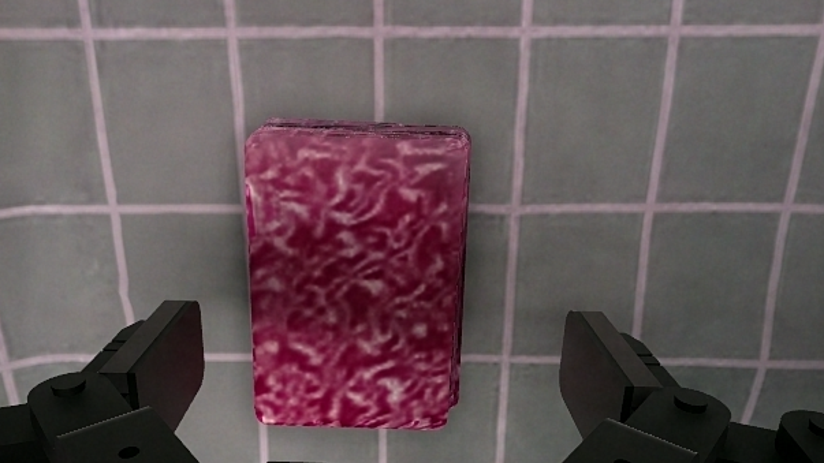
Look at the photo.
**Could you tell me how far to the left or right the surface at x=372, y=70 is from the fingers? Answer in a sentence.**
Seen from the wrist camera, the surface at x=372, y=70 is offset from the fingertips by 3 mm left.

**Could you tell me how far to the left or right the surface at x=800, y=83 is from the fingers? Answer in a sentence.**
Seen from the wrist camera, the surface at x=800, y=83 is offset from the fingertips by 110 mm right.

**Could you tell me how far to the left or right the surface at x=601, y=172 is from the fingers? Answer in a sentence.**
Seen from the wrist camera, the surface at x=601, y=172 is offset from the fingertips by 60 mm right.

